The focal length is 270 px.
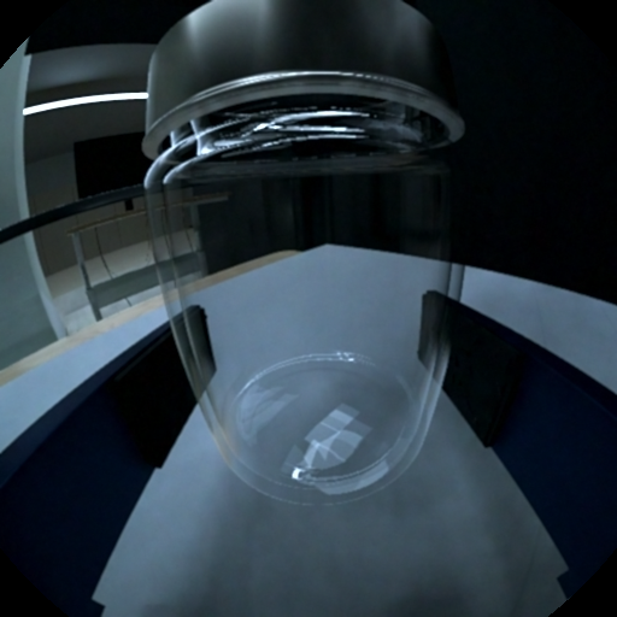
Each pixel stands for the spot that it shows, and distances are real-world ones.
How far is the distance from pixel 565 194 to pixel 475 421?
1.138 meters

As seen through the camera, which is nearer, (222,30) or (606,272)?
(222,30)

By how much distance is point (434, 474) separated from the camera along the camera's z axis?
0.078 metres

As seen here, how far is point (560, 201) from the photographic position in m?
0.620

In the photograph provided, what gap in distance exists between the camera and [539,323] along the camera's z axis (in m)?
0.159

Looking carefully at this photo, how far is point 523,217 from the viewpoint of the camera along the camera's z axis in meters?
0.744

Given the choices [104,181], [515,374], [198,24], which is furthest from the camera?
[104,181]

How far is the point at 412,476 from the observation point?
3.11 inches

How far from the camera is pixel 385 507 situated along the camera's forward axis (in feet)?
0.229

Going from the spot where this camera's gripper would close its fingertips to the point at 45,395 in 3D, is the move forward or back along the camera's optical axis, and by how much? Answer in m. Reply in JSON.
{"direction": "forward", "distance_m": 0.021}

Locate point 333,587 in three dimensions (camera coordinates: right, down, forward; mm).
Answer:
(7, 79, 46)

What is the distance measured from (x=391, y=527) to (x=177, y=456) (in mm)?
86

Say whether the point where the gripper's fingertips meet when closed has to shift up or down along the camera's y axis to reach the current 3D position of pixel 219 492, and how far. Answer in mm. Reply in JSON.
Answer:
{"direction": "down", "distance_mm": 57}

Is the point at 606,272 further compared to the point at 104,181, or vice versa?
the point at 104,181

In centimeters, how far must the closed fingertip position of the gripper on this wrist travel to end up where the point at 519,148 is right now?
110.2

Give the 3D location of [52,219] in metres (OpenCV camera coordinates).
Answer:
(-0.737, -0.255, 0.493)

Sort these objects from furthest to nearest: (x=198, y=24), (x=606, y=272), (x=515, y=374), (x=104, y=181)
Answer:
1. (x=104, y=181)
2. (x=606, y=272)
3. (x=515, y=374)
4. (x=198, y=24)

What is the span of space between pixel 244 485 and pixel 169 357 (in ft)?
0.185

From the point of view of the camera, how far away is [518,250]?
808mm

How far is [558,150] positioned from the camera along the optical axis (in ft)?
1.756

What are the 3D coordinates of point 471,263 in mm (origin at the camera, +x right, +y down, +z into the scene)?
(684, -189, 974)

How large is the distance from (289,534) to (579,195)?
3.952 ft

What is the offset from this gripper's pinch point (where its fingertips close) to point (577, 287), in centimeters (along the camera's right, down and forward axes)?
(106.1, -9.2, 58.6)

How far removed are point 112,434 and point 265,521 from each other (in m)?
0.059

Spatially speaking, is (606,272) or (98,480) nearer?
(98,480)

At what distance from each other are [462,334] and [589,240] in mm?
1164

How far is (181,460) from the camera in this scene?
0.293 ft
